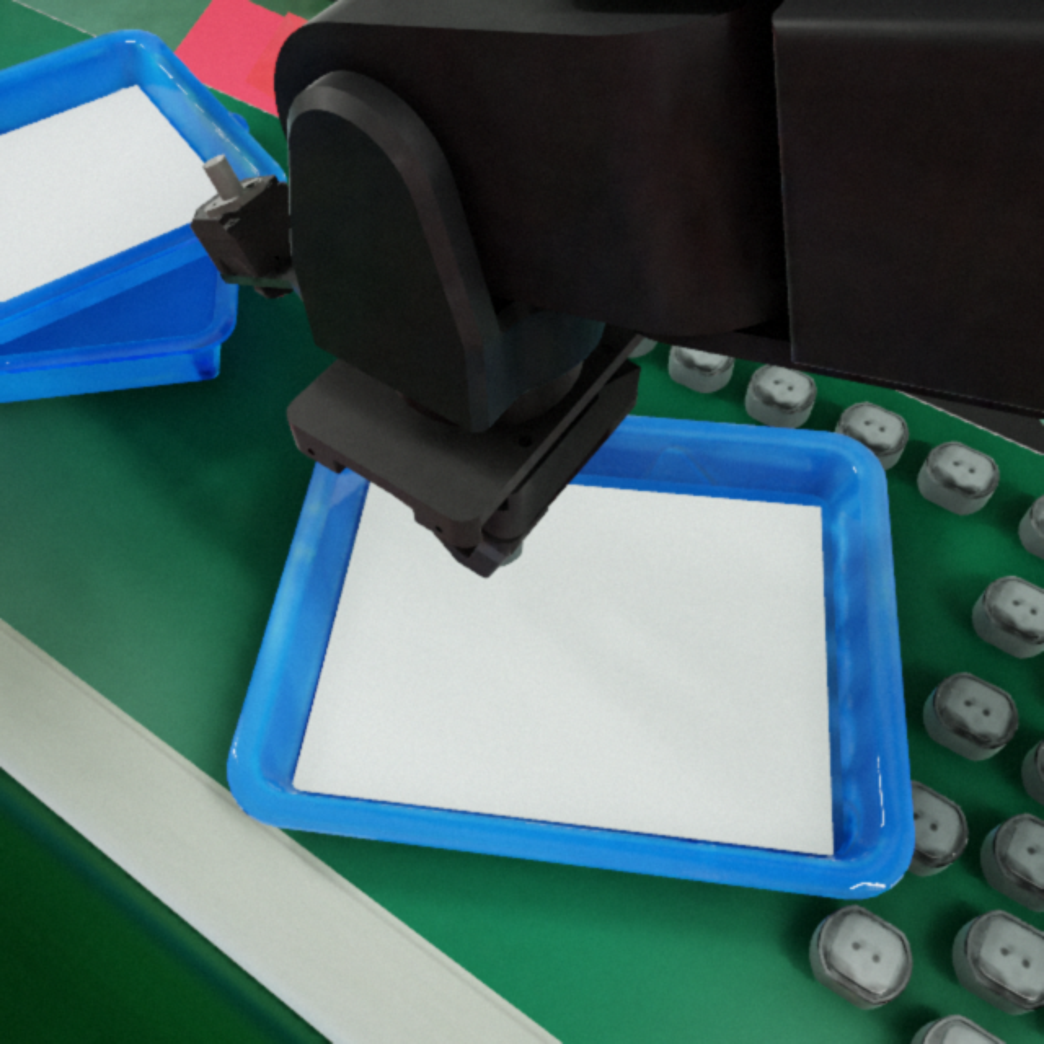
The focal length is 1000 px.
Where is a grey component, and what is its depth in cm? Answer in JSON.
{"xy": [984, 958], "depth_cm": 29.6}
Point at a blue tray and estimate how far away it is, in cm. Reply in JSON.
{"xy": [873, 658], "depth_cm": 33.9}
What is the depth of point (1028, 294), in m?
0.142
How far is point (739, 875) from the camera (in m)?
0.301
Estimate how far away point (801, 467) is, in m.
0.393
